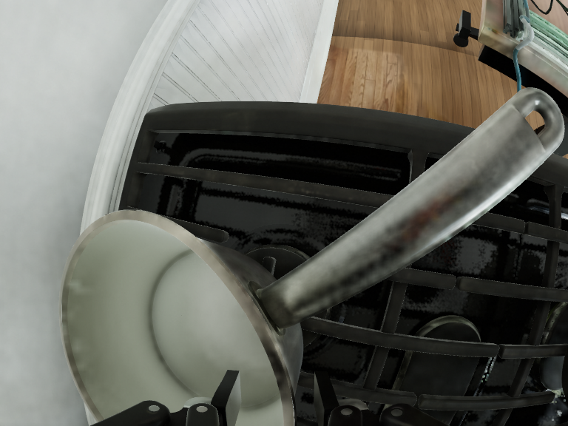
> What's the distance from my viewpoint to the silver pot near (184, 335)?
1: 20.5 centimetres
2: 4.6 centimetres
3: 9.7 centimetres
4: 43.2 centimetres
1: 20.5 centimetres
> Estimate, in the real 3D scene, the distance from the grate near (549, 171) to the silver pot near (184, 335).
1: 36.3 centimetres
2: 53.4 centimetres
1: 36.3 centimetres
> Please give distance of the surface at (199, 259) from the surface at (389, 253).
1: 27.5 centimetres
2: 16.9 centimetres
2: 16.9 centimetres
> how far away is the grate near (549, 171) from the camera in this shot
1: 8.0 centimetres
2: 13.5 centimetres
2: 13.5 centimetres
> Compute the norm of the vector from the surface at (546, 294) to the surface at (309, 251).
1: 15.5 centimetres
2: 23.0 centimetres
2: 23.0 centimetres
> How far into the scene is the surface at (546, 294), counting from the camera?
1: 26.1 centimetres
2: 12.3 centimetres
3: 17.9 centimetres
2: 12.3 centimetres
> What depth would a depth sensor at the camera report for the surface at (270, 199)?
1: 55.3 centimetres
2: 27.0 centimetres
2: 27.0 centimetres
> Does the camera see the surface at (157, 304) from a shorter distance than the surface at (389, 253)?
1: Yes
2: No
2: No
